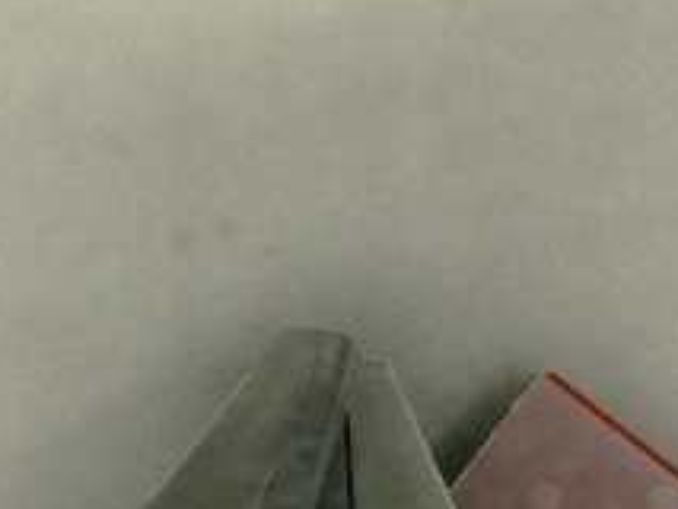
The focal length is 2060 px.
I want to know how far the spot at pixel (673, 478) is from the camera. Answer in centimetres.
14.9 centimetres.

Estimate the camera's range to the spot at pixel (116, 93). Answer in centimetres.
15.6 centimetres.

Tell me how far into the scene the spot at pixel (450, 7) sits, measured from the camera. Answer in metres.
0.154 metres.

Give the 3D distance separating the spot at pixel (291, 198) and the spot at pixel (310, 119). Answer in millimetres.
6 millimetres.

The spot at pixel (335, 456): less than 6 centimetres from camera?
No.

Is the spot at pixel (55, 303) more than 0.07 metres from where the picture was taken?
Yes.

